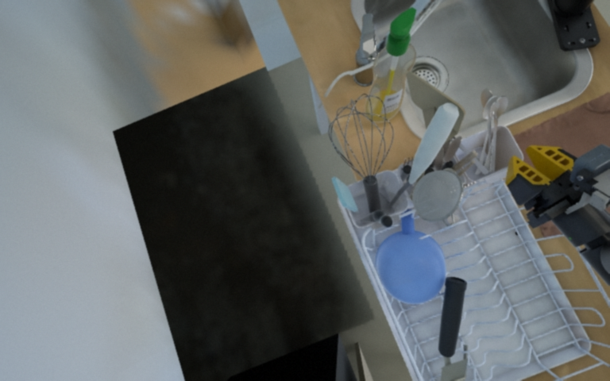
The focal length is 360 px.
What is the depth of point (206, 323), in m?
1.586
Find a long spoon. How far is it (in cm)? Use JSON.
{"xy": [495, 105], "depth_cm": 52.0}
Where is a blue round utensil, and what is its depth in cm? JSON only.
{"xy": [396, 262], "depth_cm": 57.0}
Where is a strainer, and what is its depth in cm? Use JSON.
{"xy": [443, 197], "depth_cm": 49.2}
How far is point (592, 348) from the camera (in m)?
0.624
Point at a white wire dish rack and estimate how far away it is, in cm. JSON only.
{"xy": [575, 340], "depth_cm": 61.2}
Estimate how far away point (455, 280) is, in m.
0.563
